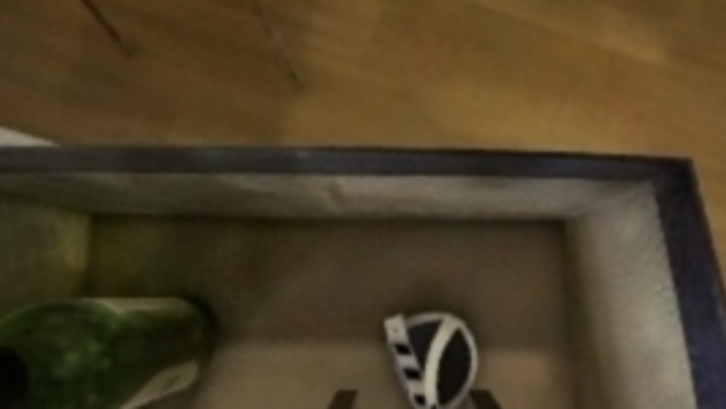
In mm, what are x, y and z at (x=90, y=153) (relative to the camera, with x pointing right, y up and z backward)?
(-84, 16, -166)

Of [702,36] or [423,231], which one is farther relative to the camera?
[702,36]

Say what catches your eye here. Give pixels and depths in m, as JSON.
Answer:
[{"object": "green bottle", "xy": [58, 369], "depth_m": 0.163}, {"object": "white framed glasses", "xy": [421, 348], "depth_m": 0.247}]

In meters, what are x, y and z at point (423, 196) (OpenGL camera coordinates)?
(0.028, 0.003, -0.207)

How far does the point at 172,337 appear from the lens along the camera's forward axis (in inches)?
8.68

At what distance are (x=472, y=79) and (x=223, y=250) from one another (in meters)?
0.888

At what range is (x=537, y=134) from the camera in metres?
1.015

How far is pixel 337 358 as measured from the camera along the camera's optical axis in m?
0.257

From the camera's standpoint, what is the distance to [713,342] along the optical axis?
142 millimetres

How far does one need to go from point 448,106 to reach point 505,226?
0.824 metres

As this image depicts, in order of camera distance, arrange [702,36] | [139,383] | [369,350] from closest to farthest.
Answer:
[139,383]
[369,350]
[702,36]

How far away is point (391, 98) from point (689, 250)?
0.944m

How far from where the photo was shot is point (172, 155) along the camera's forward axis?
0.543 ft

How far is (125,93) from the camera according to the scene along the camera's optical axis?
1126mm

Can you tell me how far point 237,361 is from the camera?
0.863ft

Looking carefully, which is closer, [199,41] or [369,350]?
[369,350]

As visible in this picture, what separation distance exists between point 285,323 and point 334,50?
0.919 metres

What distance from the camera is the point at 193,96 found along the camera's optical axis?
1.109m
